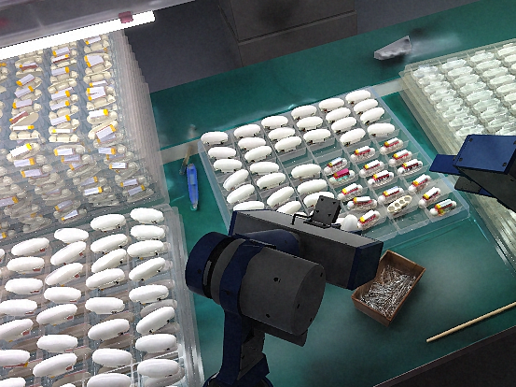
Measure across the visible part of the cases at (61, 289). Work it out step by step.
Real span ≈ 17.6 cm
Edges: (54, 325), (75, 228)
Span in pixels = √((75 − 54)² + (325 − 228)²) = 99 px
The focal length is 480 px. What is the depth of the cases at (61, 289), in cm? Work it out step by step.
Distance from the camera = focal length × real span / span in pixels = 480 × 17.6 / 99 = 85.3 cm
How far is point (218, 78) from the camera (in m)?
1.304
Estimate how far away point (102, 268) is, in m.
0.820
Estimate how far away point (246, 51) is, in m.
2.242
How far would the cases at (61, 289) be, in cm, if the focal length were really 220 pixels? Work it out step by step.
Distance from the camera = focal length × real span / span in pixels = 220 × 17.6 / 99 = 39.1 cm
